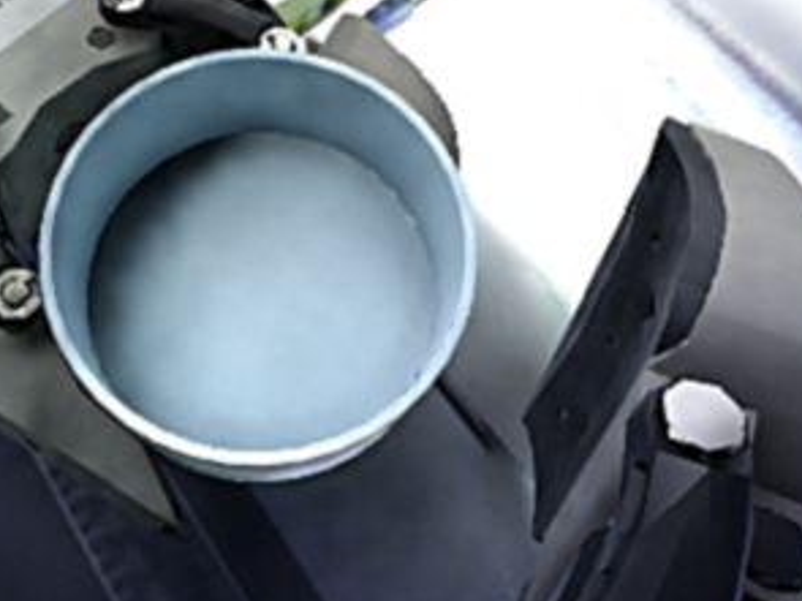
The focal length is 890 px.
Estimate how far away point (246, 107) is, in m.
0.169
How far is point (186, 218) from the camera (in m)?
0.172
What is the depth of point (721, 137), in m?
0.093
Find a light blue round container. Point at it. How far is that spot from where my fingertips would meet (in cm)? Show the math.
Where the fingertips would meet: pixel (244, 155), depth ≈ 13.2 cm
Light blue round container: pixel (278, 316), depth ≈ 16.5 cm
Forward = object depth − fingertip depth = 16.5 − 13.2 = 3.3 cm
Right of the fingertips ≈ 0.5 cm
Down from the fingertips ≈ 2.8 cm
Straight-line distance = √(forward² + right² + down²) = √(3.3² + 0.5² + 2.8²) = 4.4 cm
